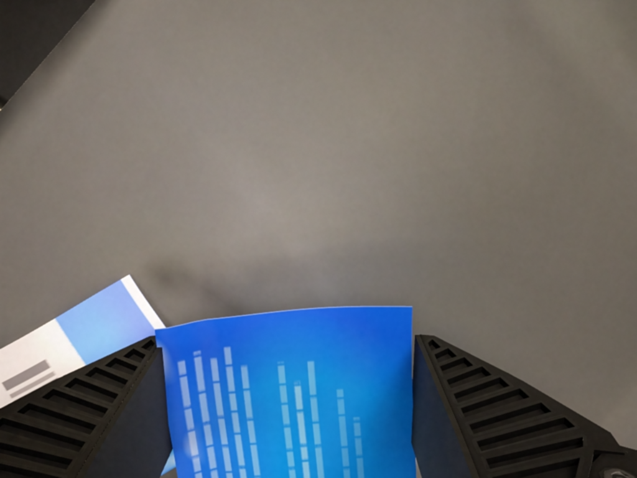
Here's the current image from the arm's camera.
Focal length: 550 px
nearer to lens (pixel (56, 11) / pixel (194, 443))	Pixel (194, 443)
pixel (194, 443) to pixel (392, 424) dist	1.8 inches
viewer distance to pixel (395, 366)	4.9 inches
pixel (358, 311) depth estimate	4.7 inches
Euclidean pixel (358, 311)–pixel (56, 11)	20.4 inches
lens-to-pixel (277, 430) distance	5.0 inches
